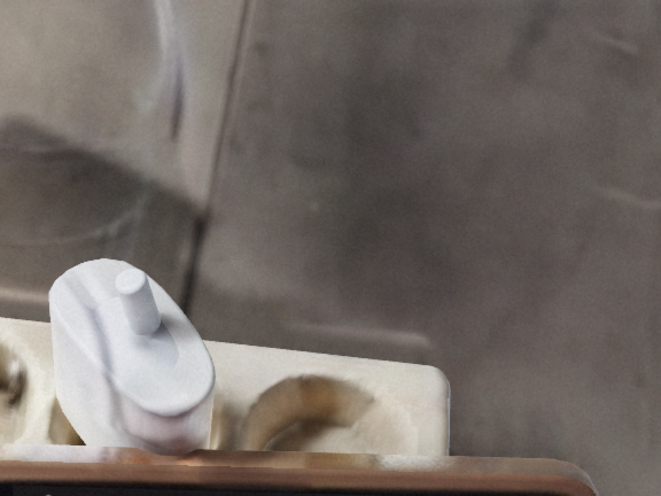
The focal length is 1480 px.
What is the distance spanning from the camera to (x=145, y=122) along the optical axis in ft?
1.566

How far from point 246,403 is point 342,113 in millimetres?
147

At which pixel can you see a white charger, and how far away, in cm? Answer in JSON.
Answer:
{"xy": [132, 343], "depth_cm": 32.2}

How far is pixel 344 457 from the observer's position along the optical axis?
33.3cm

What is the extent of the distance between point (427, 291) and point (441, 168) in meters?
0.049

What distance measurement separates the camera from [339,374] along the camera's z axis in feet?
1.245

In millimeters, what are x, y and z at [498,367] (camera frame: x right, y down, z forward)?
(49, 35, 435)

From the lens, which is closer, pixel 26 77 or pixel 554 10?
pixel 26 77

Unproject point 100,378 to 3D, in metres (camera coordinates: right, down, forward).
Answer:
(-0.050, 0.028, 0.320)

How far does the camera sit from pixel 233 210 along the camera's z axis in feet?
1.508

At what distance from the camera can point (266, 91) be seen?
49.1cm

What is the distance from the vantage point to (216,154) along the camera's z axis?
47.2 cm

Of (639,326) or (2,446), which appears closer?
(2,446)

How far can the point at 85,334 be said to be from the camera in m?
0.322

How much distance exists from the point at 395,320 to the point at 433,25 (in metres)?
0.126

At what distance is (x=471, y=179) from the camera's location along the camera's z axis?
477 millimetres

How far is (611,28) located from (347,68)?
98mm
